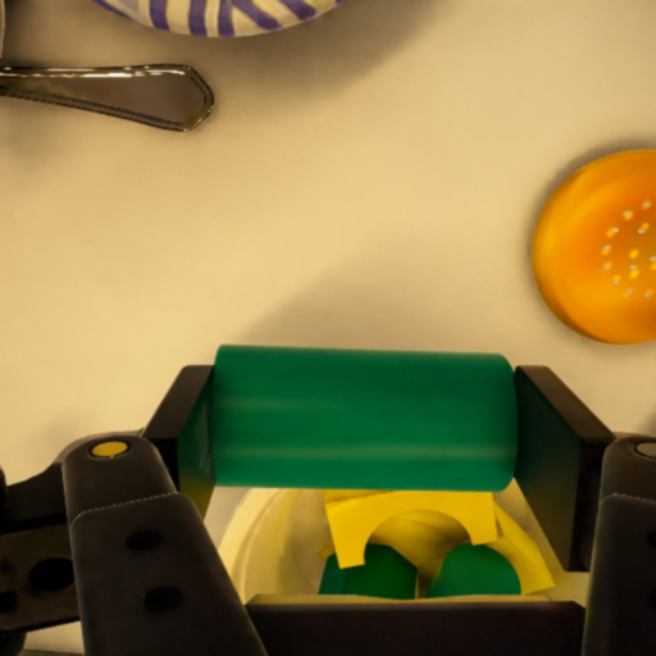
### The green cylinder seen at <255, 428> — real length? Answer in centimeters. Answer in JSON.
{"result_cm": 6}

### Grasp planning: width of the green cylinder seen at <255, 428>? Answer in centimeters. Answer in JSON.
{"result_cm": 3}

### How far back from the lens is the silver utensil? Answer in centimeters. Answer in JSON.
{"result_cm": 24}

